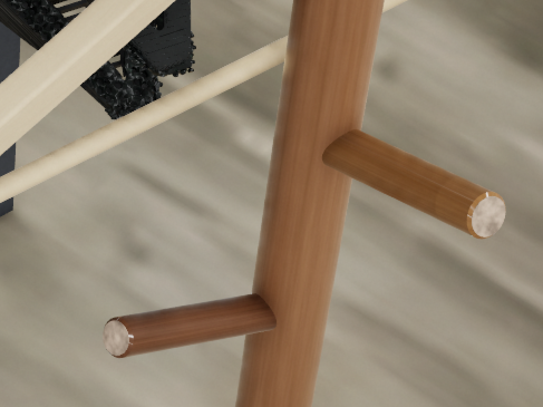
What distance separates the spot at column 233, row 242 from the brown wooden coat rack located at column 268, row 321 (feet)? Round it. 4 ft
What distance is there between the spot at column 393, row 61 and the spot at column 87, row 268 (feet)? Round it. 1 ft
How far back is the spot at column 138, row 271 relative to the brown wooden coat rack located at column 268, row 321, as seen by the camera (feet)? Round it. 4 ft
Guess how far the spot at column 393, row 61 is from the lens. In feet, please. Round it. 8 ft
From where the camera sits, does the spot at column 134, row 273 lie nearer than the spot at column 306, row 243? (yes/no) No
The spot at column 87, row 268 is less than 10 ft from camera, true? (yes/no) Yes
